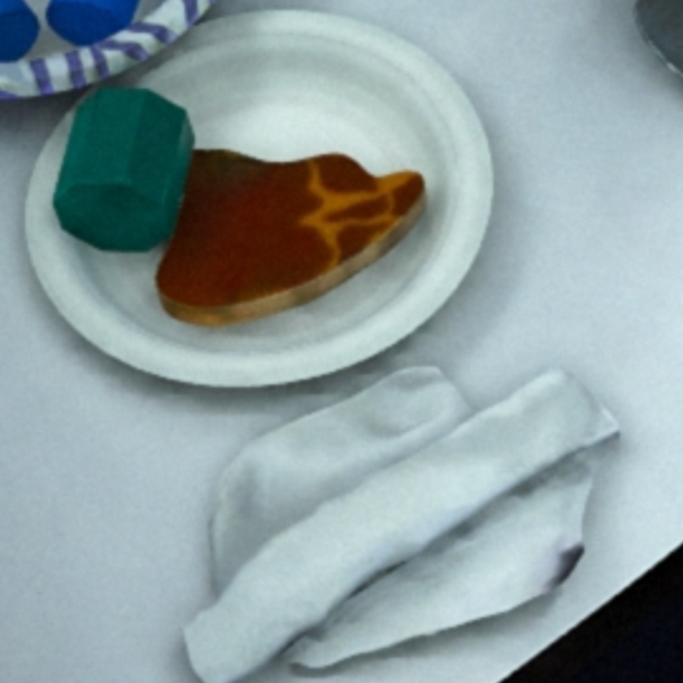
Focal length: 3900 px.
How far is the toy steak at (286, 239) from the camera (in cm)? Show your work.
Physical size: about 7.4 cm
Edges: (172, 236), (399, 242)
Apparent size = sqrt((399 - 172)^2 + (242 - 236)^2) = 227 px
Depth = focal length * physical size / apparent size = 3900 * 7.4 / 227 = 127.1 cm
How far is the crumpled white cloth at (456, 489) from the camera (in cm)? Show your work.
Physical size: about 12.9 cm
Edges: (212, 565), (607, 443)
Apparent size = sqrt((607 - 212)^2 + (565 - 443)^2) = 413 px
Depth = focal length * physical size / apparent size = 3900 * 12.9 / 413 = 121.8 cm
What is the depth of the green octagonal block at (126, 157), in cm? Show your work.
Physical size: about 5.5 cm
Edges: (104, 250), (144, 88)
Apparent size = sqrt((144 - 104)^2 + (250 - 88)^2) = 167 px
Depth = focal length * physical size / apparent size = 3900 * 5.5 / 167 = 128.4 cm
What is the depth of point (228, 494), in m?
1.223
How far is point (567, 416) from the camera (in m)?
1.234
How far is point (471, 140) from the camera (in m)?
1.300
